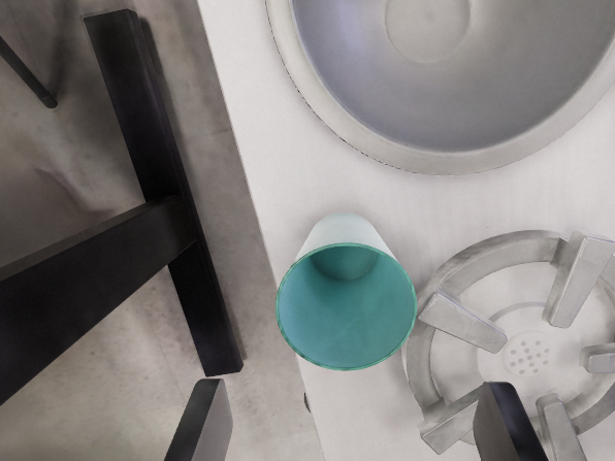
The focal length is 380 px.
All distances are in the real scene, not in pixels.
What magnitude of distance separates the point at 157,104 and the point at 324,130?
1.604 ft

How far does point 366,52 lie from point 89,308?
34.5 cm

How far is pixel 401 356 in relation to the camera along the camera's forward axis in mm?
211

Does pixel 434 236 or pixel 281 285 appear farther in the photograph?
pixel 434 236

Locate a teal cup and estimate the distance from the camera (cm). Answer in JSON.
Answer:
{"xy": [374, 310], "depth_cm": 16.1}

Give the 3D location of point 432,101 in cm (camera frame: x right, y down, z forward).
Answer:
(7.3, -7.5, 21.6)

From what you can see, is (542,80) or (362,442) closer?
(542,80)

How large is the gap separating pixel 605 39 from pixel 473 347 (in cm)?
15.9

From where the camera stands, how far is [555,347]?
0.621 ft

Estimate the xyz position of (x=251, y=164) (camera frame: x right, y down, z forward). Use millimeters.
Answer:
(-26, -32, 188)

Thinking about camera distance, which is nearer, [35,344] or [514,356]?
[514,356]

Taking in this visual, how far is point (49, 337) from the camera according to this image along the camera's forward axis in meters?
0.337

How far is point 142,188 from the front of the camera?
24.71 inches

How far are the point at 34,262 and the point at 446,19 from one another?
37.2 centimetres

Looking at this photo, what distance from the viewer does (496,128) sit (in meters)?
0.188

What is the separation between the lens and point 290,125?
181 millimetres

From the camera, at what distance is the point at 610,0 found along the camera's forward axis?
0.524 feet

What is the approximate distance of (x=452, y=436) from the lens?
0.193m
